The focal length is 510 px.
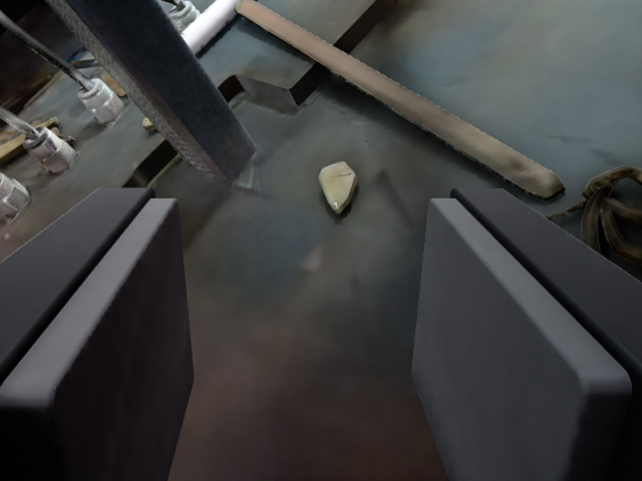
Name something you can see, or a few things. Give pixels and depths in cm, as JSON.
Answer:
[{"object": "tangled strip", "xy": [597, 188], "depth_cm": 18.7}, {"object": "flat wooden stick", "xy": [515, 171], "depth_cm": 20.6}, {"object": "grey steel post", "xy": [182, 80], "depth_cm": 23.1}, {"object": "cream angular chip", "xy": [336, 179], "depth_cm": 23.4}]

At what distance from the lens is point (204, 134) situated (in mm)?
251

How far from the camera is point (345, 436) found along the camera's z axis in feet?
0.581

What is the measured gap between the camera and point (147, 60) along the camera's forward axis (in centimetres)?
21.7

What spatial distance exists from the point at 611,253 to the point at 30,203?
0.305 meters

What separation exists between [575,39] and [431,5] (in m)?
0.087

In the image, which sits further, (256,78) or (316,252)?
(256,78)

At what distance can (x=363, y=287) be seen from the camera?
0.207m

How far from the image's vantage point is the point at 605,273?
4.2 centimetres

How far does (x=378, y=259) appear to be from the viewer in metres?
0.212

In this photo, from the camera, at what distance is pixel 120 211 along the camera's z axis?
0.053 meters

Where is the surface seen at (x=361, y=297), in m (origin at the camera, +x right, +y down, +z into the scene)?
(0.016, 0.023, 0.205)

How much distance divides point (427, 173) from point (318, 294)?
72 millimetres

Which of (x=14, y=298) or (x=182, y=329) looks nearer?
(x=14, y=298)

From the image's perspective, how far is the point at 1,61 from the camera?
0.453 metres

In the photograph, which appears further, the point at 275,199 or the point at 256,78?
the point at 256,78

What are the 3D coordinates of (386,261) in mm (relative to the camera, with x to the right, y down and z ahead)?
(27, 8, 210)

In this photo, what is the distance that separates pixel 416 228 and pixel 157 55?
132mm
